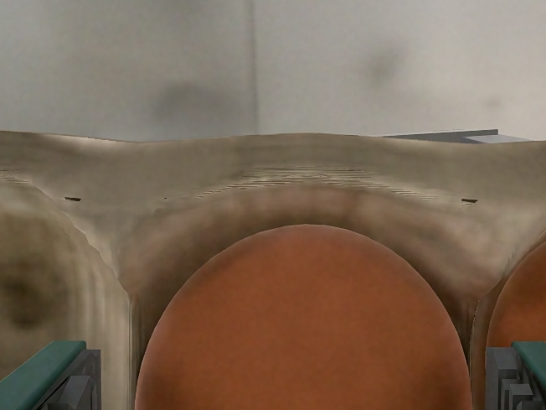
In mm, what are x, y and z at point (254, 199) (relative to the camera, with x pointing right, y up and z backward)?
(-3, 1, -141)

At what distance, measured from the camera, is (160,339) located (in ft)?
0.40

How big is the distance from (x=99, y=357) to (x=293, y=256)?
0.03 m

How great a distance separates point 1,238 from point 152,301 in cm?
3.3

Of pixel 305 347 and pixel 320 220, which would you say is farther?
pixel 320 220

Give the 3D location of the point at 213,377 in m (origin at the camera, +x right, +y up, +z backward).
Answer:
(-0.007, -0.020, -0.112)

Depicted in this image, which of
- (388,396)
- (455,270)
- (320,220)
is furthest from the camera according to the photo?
(320,220)

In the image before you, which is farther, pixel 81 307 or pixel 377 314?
pixel 81 307

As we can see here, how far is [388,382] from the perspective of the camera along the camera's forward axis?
0.11m

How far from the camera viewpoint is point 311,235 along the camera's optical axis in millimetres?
129

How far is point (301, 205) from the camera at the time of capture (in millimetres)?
146

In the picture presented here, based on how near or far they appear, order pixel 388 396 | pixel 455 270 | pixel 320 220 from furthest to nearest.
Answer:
pixel 320 220 > pixel 455 270 > pixel 388 396

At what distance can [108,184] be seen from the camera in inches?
4.66

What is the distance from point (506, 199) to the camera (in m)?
0.11

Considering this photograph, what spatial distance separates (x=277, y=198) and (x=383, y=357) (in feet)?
0.12

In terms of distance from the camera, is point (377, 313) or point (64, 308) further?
point (64, 308)

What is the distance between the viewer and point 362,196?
0.14 metres

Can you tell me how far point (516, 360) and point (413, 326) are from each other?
16 mm

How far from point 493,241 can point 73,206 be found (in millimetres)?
51

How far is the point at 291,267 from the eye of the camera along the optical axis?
12.0cm

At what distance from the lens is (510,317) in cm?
13.2

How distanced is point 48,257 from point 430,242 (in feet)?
0.21

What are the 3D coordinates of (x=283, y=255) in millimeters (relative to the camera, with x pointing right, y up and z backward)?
(1, -6, -123)
